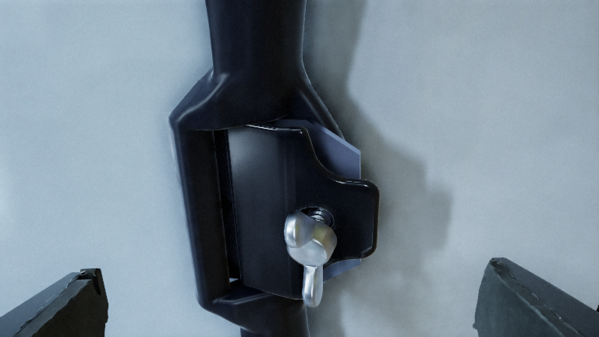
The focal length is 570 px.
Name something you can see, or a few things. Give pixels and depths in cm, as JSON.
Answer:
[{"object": "black spokeshave", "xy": [264, 124], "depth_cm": 11.1}]

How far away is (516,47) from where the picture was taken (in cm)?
11.8

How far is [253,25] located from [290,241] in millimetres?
40

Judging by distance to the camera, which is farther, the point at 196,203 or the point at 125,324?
the point at 125,324

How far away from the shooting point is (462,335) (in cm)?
16.4

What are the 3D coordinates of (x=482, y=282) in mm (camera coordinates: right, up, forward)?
(31, -19, 97)

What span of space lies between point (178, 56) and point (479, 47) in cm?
6.1

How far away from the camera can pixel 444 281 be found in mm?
152

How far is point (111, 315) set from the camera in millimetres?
151

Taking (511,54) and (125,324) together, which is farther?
(125,324)

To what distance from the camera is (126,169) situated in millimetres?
128

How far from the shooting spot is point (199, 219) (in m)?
0.121

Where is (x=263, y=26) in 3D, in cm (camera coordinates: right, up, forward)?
(-0.6, 2.5, 10.0)

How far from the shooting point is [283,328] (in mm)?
141

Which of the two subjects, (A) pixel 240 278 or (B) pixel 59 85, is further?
(A) pixel 240 278

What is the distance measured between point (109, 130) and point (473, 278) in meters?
0.099

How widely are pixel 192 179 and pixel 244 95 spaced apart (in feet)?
0.069

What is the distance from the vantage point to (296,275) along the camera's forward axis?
12.8 centimetres
